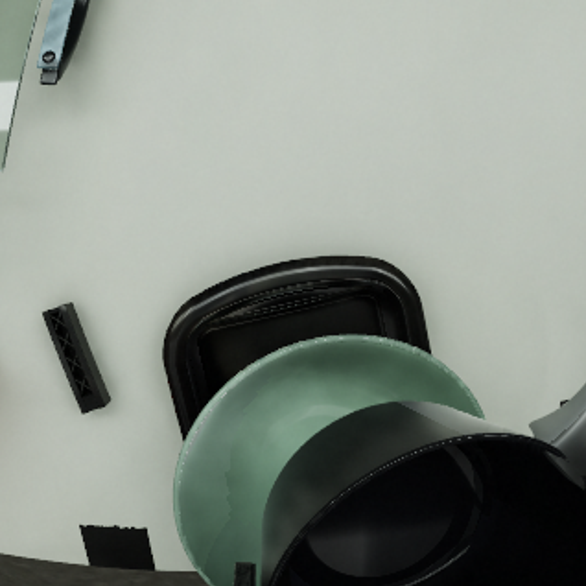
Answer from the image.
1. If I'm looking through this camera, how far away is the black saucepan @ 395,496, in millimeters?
224 mm
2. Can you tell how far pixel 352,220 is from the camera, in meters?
0.331 m
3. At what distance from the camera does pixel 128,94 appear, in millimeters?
309 mm
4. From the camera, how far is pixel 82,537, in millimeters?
319 mm
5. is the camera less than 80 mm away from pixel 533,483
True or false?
false
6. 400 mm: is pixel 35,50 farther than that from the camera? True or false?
false
